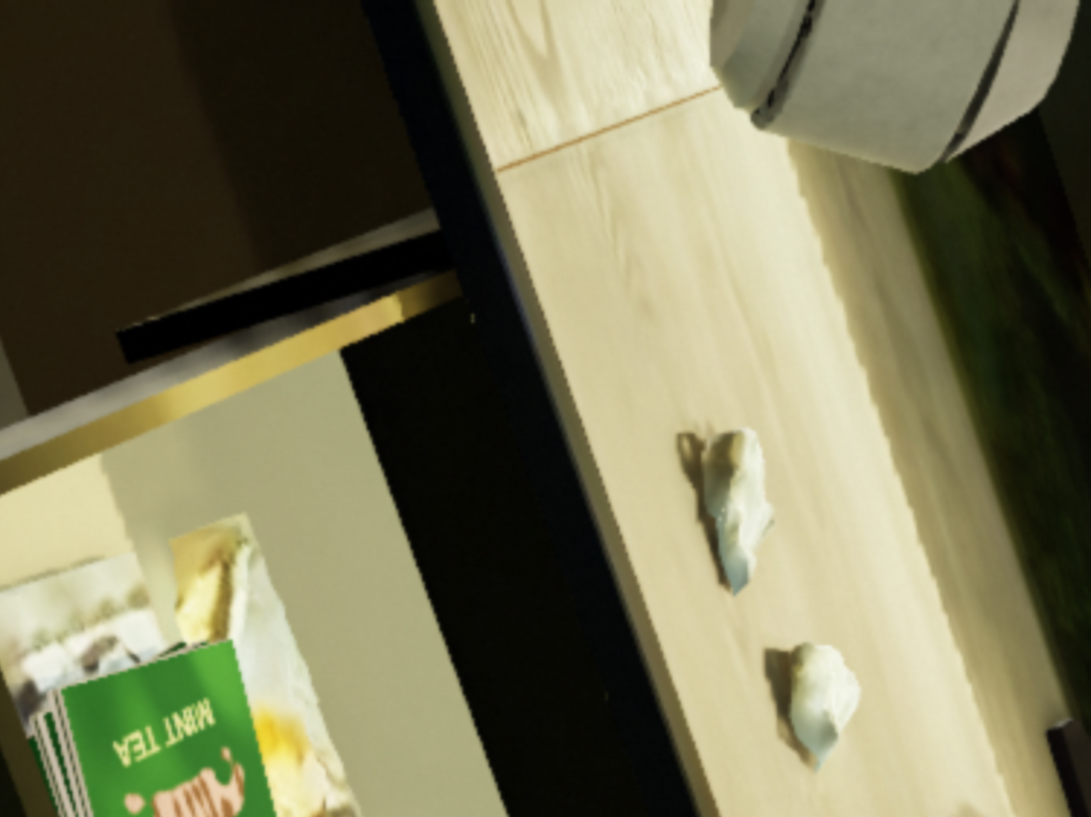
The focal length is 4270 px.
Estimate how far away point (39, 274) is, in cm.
275.4
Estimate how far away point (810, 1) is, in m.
1.332
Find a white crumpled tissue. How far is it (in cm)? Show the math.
Location: (827, 702)
Opposite edges: (826, 645), (826, 761)
Span in the image = 761 − 645 = 116 px
Real span ≈ 5.4 cm
Depth = focal length × real span / span in the image = 4270 × 5.4 / 116 = 198.8 cm
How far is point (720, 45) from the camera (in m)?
1.363
